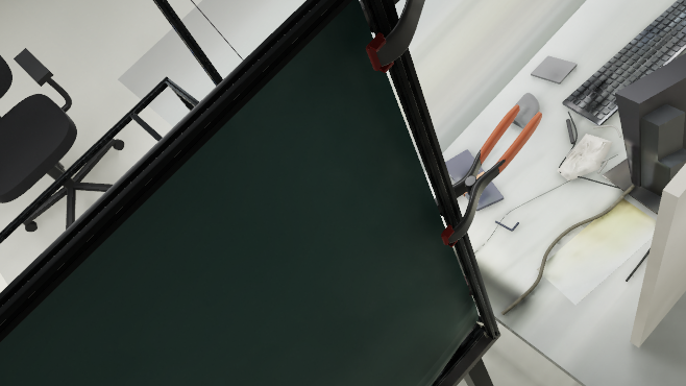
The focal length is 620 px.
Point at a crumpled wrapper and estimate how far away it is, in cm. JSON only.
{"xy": [599, 147], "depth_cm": 148.8}
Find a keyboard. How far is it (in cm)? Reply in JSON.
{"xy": [663, 44], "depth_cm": 157.5}
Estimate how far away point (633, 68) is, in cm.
157.1
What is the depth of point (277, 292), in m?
0.746
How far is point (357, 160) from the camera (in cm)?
71.3
